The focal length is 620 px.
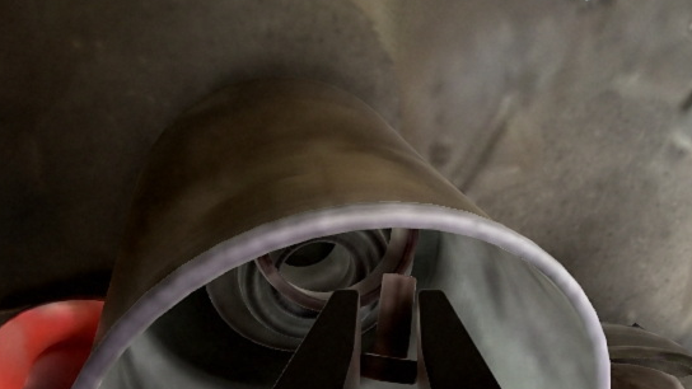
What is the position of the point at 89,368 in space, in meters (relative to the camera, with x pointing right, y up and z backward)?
(-0.031, -0.021, -0.078)

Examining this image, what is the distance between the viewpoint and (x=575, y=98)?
0.636 ft

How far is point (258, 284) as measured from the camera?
0.462ft

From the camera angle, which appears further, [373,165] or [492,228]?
[373,165]

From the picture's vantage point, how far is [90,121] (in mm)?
168

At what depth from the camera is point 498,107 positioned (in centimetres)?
19.0

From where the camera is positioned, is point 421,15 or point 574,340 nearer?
point 574,340

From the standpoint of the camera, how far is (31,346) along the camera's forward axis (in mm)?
180

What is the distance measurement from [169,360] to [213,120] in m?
0.063

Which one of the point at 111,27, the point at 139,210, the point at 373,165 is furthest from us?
the point at 111,27

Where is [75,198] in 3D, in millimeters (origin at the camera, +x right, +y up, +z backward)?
(-73, -1, -175)

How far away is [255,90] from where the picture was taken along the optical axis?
0.514 feet

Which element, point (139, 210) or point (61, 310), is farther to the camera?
point (61, 310)

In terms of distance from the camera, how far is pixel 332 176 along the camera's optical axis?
96mm

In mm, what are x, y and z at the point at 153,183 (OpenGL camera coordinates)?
(-40, 2, -133)

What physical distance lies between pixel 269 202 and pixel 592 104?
14.3 centimetres

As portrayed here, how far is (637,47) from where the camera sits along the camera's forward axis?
191 millimetres

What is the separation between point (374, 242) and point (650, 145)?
121 millimetres

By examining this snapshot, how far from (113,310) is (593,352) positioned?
73mm

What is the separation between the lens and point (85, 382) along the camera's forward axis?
0.079m

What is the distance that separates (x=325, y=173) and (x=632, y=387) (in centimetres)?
11.8

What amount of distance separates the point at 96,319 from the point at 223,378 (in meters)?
0.041

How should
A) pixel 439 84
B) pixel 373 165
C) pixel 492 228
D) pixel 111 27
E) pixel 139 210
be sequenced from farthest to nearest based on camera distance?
pixel 439 84, pixel 111 27, pixel 139 210, pixel 373 165, pixel 492 228
